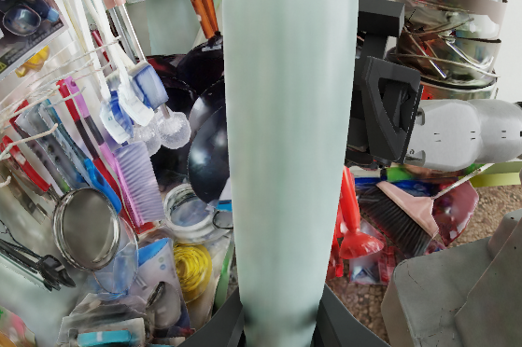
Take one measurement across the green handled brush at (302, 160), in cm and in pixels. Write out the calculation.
Real span: about 2.4 cm
Edge pixels: (229, 160), (344, 160)
Apparent span = 344 - 229 = 115 px
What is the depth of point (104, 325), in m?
0.587
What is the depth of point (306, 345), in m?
0.098
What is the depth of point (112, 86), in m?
0.630
